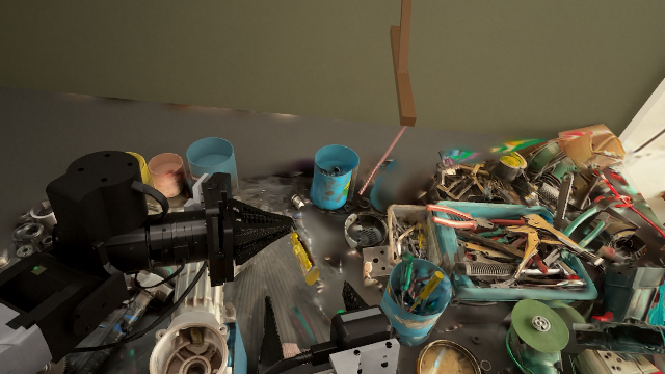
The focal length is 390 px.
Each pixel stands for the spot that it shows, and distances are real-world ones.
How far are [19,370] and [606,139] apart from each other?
133.8 centimetres

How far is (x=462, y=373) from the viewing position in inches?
27.55

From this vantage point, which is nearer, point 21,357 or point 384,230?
point 21,357

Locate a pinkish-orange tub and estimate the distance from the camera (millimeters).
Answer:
(167,164), 951 millimeters

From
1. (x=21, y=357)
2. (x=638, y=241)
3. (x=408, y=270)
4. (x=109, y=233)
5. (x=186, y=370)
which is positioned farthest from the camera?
(x=638, y=241)

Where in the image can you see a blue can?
(328, 189)

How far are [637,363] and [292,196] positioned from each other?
74.8 centimetres

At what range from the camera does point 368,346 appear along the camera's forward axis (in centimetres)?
26.7

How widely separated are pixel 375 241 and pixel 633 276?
1.733ft

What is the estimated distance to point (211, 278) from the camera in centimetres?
42.0

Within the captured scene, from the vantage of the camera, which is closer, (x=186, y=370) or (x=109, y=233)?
(x=109, y=233)

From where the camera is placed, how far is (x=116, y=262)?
376mm

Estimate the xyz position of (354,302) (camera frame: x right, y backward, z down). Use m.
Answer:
(0.021, -0.371, 0.111)

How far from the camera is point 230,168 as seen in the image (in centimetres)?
89.1

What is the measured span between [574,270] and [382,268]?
0.413m

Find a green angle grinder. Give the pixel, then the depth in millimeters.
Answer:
(533, 327), 681 millimeters

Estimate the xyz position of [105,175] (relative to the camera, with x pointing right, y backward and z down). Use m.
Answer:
(-0.196, -0.335, -0.010)

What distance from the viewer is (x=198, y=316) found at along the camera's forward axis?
49.1 cm

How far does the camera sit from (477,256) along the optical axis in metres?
0.858

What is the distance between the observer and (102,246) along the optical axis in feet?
1.111

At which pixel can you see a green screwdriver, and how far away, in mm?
[405, 262], 676 mm
